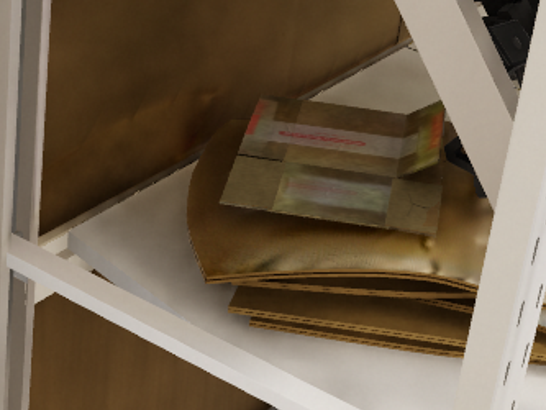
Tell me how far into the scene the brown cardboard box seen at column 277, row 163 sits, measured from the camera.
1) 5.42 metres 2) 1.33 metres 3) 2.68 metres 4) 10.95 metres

2

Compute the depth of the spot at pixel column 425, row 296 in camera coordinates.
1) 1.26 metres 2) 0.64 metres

1

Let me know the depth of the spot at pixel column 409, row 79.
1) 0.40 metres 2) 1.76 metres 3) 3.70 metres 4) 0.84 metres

2

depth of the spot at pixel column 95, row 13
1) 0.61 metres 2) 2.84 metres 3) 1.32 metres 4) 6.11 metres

3

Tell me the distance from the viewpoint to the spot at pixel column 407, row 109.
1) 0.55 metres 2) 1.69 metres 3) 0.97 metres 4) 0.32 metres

2

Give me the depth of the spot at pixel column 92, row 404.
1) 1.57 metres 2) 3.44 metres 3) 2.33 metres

1

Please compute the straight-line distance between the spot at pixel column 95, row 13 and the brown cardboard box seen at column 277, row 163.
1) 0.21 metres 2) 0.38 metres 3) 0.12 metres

1

